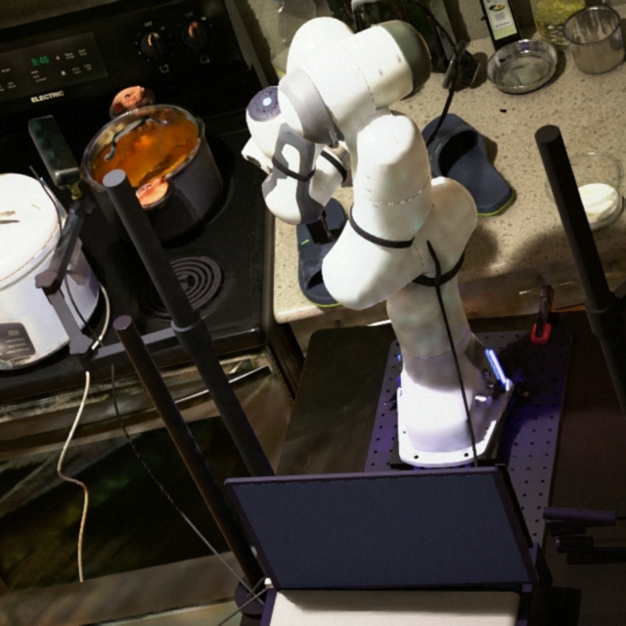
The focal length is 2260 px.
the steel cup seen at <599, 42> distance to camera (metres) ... 3.97
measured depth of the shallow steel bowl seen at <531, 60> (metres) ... 4.10
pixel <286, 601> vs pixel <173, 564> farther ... pixel <173, 564>
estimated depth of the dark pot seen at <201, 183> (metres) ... 3.95
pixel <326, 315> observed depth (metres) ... 3.89
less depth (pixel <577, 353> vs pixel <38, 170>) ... pixel <577, 353>
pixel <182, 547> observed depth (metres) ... 4.15
